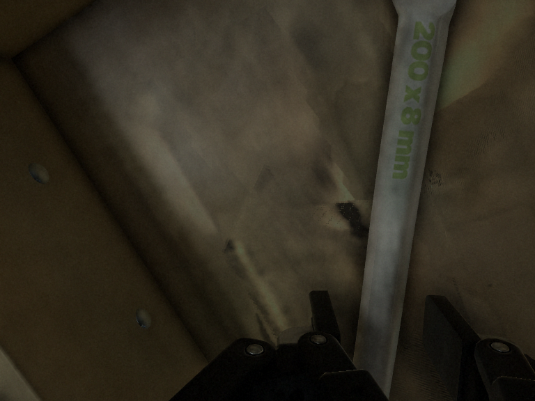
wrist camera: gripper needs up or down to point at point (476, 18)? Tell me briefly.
Up.
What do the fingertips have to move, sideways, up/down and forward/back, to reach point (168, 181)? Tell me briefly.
Estimate: 8.3 centimetres to the left, 5.1 centimetres up and 1.0 centimetres forward.
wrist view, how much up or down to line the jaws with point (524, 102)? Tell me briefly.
You need 8.2 centimetres up.
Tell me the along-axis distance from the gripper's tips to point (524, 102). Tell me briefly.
0.8 centimetres more.
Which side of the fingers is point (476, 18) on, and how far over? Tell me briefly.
From here, 3.3 centimetres to the right.
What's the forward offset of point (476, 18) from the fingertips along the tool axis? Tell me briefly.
0.7 centimetres forward.
